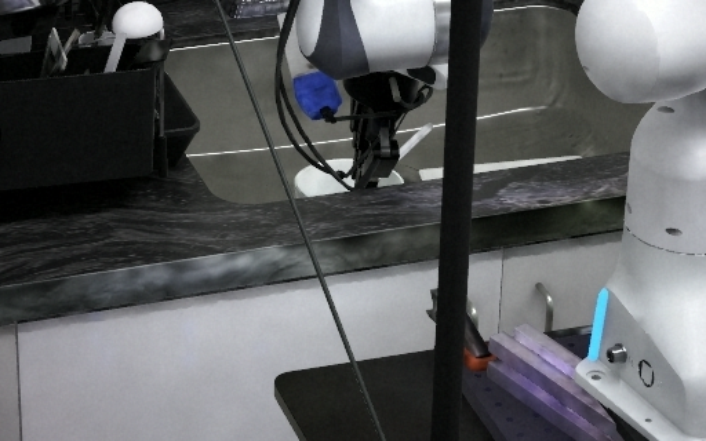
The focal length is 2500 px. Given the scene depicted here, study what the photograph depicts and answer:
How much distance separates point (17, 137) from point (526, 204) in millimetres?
492

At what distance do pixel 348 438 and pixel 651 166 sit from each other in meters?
0.365

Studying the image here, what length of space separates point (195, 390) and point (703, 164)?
1.936 ft

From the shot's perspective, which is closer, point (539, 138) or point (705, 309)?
point (705, 309)

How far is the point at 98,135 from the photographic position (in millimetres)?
2310

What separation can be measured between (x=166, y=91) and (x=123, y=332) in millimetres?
304

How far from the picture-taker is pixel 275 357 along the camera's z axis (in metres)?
2.388

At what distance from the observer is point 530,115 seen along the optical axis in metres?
2.902

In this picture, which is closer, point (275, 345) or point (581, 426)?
point (581, 426)

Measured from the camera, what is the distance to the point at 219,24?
277.0cm

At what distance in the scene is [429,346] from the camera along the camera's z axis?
2.444 meters

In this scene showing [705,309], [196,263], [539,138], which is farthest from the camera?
[539,138]

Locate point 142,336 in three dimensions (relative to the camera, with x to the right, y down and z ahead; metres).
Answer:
(-0.195, 0.108, 2.326)

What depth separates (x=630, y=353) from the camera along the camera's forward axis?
2.110 metres

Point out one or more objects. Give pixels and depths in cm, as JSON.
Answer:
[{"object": "grey utensil", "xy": [58, 53], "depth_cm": 226.8}, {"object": "white scoop", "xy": [127, 21], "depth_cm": 232.1}, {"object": "white spoon", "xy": [425, 131], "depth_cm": 269.7}]

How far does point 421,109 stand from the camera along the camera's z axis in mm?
2859

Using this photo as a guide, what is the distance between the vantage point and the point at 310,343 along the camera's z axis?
239.5cm

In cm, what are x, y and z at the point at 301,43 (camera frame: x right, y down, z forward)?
(-4.7, -16.3, 229.9)
